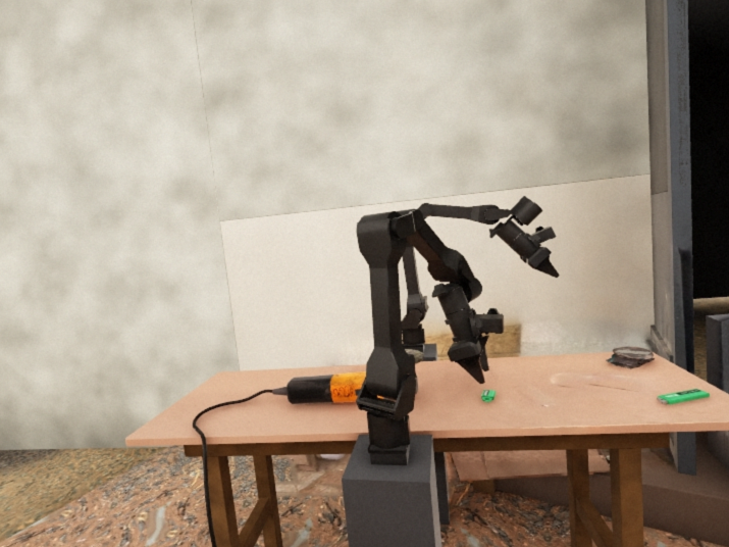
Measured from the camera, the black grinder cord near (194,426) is 0.83 metres away.
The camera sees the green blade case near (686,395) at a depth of 0.77 metres.
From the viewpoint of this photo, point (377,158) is 1.65 metres away.
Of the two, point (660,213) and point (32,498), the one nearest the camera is point (660,213).
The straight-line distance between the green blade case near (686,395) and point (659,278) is 0.83 metres.
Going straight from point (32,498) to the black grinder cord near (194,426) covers 1.43 metres.
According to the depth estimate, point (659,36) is 1.24 metres from the camera.
